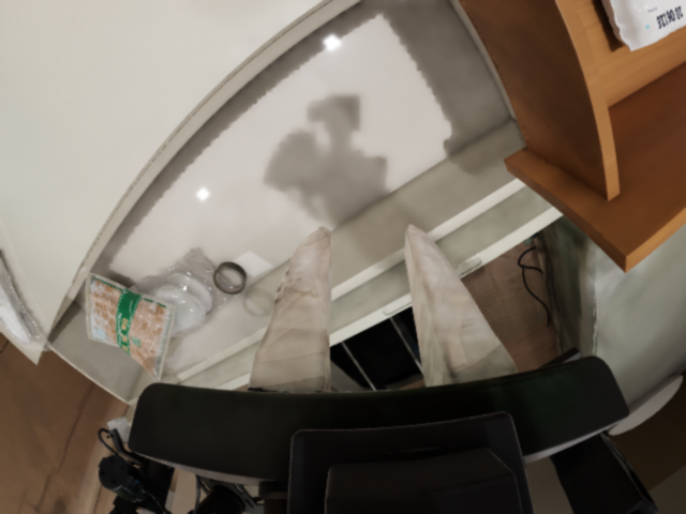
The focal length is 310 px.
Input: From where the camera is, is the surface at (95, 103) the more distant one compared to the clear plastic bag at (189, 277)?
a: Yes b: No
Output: b
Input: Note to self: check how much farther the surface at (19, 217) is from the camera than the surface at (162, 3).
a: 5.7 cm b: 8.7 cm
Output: b
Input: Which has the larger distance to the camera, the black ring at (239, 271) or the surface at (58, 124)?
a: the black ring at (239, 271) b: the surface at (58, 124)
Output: a
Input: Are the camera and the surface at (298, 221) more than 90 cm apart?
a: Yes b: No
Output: b
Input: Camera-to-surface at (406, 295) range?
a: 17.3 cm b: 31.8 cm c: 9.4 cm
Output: b
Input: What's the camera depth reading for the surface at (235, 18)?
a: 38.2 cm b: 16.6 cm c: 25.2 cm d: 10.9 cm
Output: b
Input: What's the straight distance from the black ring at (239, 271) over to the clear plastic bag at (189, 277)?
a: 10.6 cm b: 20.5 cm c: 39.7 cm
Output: a
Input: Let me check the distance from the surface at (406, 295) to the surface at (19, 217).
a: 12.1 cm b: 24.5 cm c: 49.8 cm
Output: c
